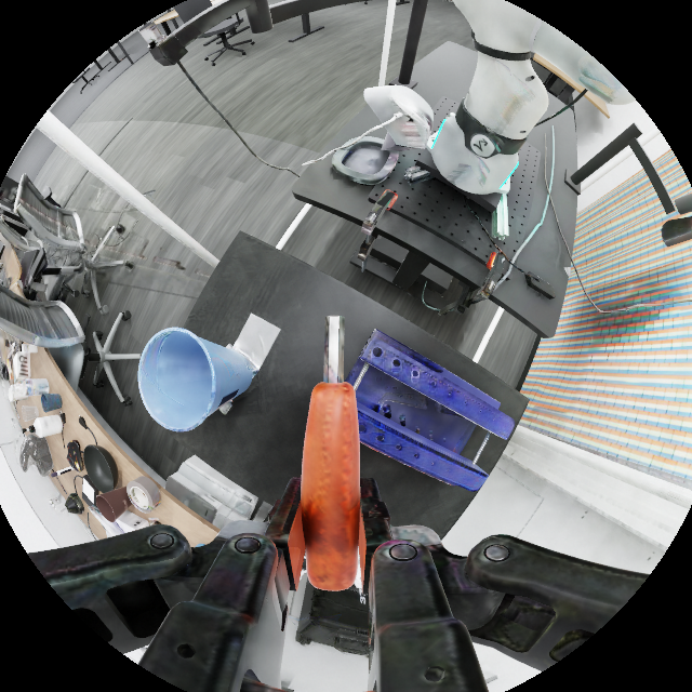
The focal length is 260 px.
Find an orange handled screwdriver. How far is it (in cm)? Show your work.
Location: (331, 546)
Edge pixels: (302, 453), (360, 453)
Span in pixels = 360 - 302 = 58 px
Physical span ~ 1.5 cm
Depth = focal length * physical span / span in pixels = 260 * 1.5 / 58 = 6.7 cm
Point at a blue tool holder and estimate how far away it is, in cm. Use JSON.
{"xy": [434, 413], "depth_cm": 32.1}
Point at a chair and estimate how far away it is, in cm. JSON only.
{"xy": [71, 241], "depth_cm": 83.7}
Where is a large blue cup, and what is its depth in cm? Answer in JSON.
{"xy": [175, 357], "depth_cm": 23.7}
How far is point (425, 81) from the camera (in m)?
0.46
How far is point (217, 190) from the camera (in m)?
1.34
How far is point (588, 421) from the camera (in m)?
0.65
